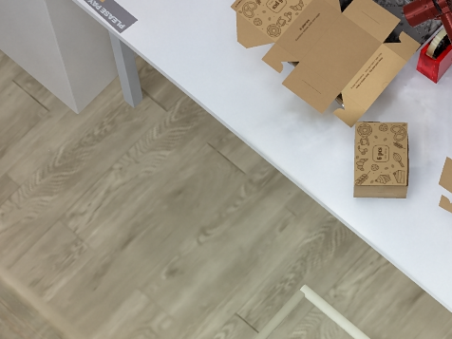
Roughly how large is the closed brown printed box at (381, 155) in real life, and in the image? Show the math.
Physical size ≈ 17.9 cm
Edge pixels: (380, 198), (382, 122)
Size in the image = √((382 − 380)² + (198 − 122)²) = 76 px
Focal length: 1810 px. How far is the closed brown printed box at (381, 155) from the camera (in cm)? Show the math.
Depth = focal length × physical size / size in the image = 1810 × 17.9 / 76 = 426.3 cm
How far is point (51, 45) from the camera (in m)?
4.918
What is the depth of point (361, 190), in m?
4.258
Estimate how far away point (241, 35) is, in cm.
434.5
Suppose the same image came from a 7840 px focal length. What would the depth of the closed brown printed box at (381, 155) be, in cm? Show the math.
Depth = focal length × physical size / size in the image = 7840 × 17.9 / 76 = 1846.5 cm
